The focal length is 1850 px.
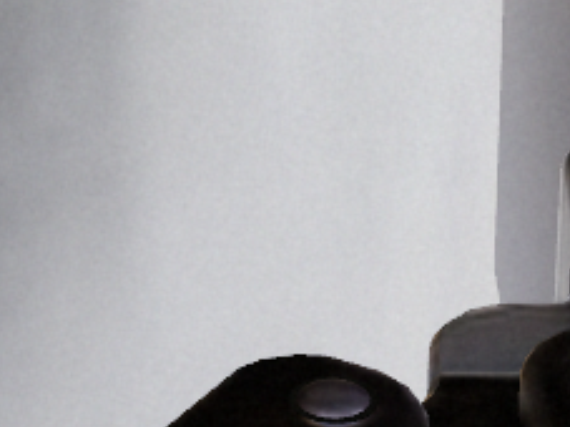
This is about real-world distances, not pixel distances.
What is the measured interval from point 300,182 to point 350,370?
13.84 inches

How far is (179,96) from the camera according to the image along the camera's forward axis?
409mm

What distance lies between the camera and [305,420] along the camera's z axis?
115mm

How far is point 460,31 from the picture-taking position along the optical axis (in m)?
0.568

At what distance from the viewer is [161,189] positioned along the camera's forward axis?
16.00 inches

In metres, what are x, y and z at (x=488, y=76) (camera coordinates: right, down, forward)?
(0.066, -0.044, 0.596)

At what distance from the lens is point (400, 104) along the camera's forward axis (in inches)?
20.82

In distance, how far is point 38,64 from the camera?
1.170 ft

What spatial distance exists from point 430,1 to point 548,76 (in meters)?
0.284

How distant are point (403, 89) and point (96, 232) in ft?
0.550

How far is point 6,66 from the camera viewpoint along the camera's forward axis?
347 mm

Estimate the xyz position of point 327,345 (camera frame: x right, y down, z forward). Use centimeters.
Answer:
(1.2, 3.5, 50.0)

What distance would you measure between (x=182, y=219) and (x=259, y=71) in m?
0.048

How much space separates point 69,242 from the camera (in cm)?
37.4

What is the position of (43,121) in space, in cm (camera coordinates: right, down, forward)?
(-4.6, -1.8, 36.0)

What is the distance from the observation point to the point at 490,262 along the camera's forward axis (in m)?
0.618
